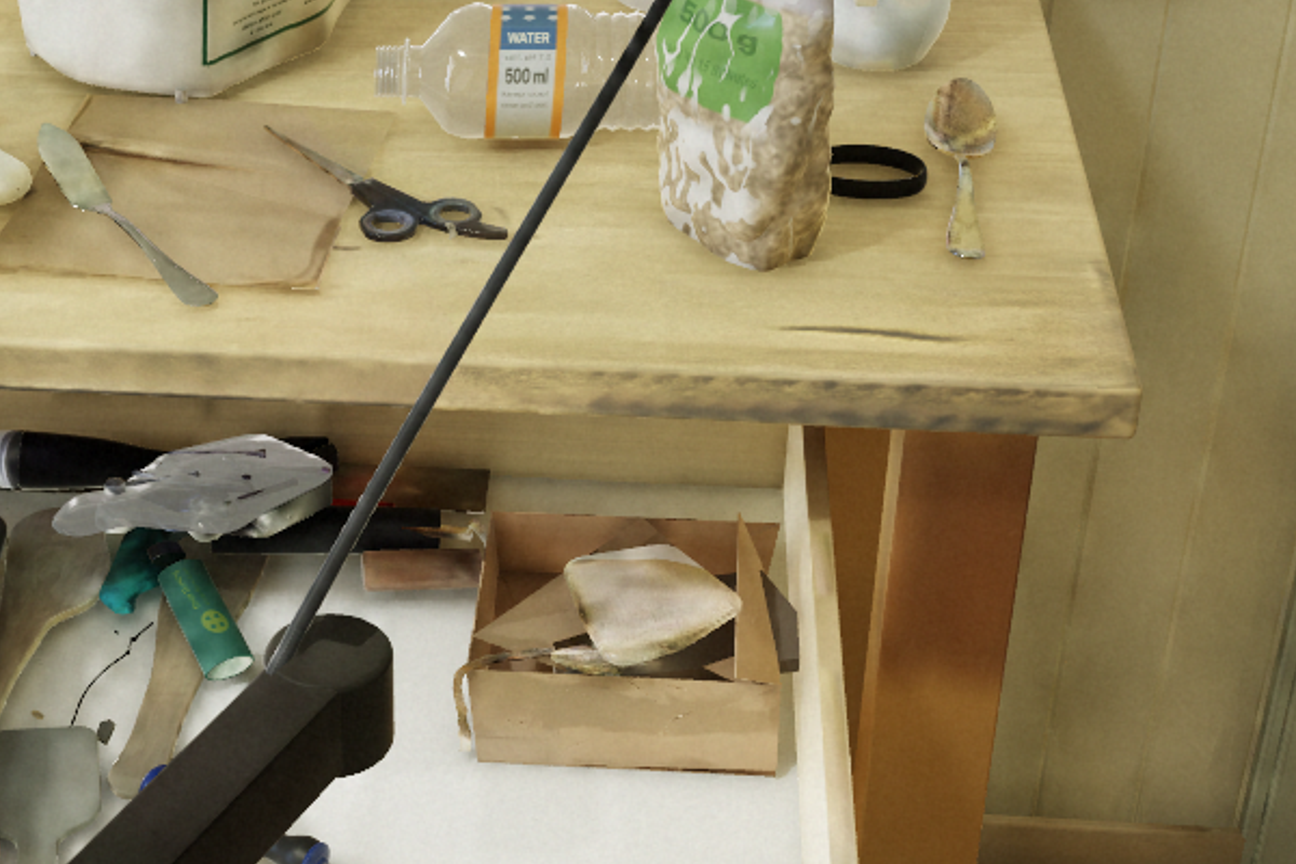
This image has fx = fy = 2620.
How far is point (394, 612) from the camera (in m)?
1.36
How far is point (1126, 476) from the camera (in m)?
2.01
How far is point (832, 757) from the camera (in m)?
1.11
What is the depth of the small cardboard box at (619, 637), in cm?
128.2
